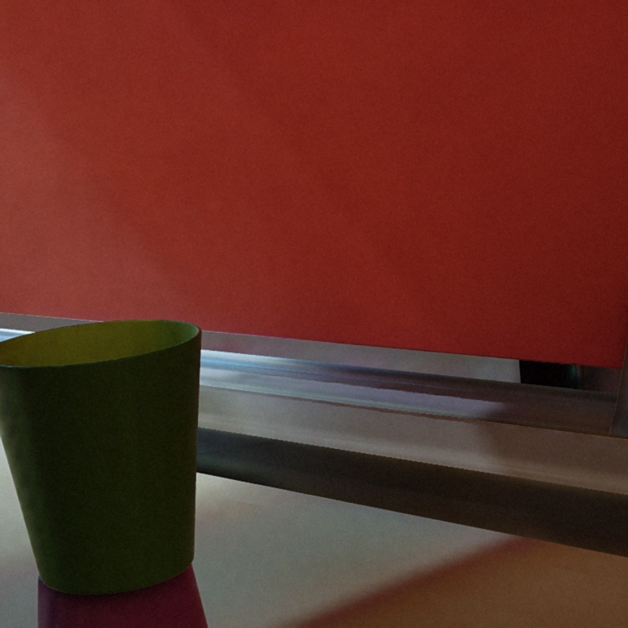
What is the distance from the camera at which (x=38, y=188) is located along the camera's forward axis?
1.109 m

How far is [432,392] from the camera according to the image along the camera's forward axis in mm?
890

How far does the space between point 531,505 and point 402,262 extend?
16.1cm

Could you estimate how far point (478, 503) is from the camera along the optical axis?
2.716 feet

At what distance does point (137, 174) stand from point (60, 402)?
1.802 feet

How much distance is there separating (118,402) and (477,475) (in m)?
0.368

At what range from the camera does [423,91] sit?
84.2 centimetres

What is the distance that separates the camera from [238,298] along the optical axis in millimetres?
981

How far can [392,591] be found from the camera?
0.722 metres

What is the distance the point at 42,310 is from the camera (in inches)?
44.64

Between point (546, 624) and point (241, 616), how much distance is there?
140 millimetres

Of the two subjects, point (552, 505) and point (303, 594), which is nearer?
point (303, 594)

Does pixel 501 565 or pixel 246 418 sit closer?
pixel 501 565

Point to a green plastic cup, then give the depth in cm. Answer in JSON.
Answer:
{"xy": [78, 455], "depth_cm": 49.7}

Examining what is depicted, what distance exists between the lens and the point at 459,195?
83.8cm

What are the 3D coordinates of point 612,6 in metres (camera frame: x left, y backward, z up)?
(-0.144, -0.749, 0.148)

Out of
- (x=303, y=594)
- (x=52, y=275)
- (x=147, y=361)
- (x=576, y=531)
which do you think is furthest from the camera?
(x=52, y=275)

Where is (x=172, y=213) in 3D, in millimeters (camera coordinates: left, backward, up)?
(92, -1009, 65)
